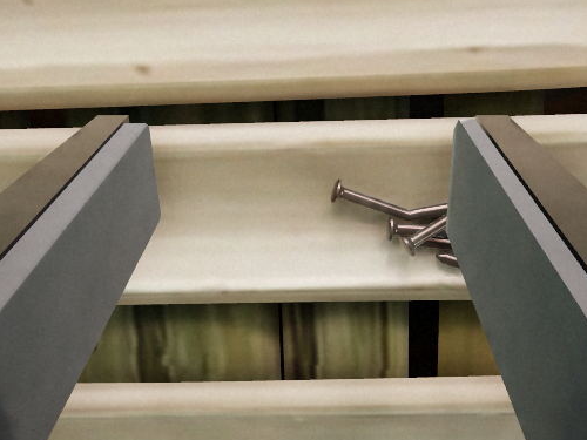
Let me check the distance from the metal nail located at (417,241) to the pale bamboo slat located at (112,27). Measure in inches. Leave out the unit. 2.4
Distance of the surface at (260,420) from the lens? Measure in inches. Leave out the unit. 4.1
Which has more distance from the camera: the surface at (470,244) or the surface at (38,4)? surface at (38,4)
